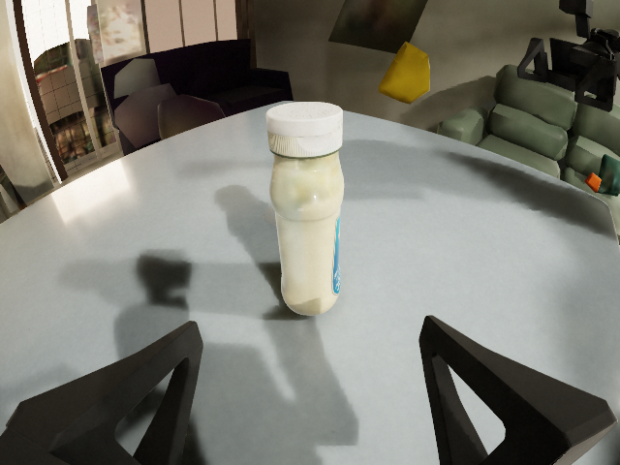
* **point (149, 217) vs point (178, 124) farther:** Point (178, 124).
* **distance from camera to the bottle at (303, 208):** 150 mm.
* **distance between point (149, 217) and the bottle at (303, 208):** 254 mm.
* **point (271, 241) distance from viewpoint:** 279 mm.
